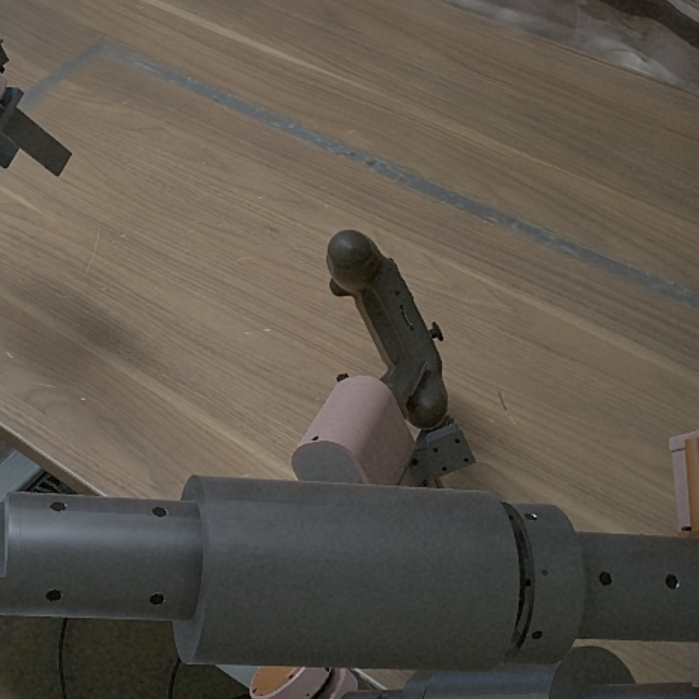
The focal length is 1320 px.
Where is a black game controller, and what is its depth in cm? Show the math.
Pixel: (382, 277)
Opposite edges: (342, 230), (444, 418)
Size in the image = √((444 - 342)² + (418 - 230)²) = 214 px
True size ≈ 15.7 cm
Distance = focal length × true size / size in the image = 1320 × 15.7 / 214 = 96.8 cm
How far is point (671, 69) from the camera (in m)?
1.360
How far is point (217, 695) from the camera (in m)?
1.907
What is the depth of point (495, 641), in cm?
46.1
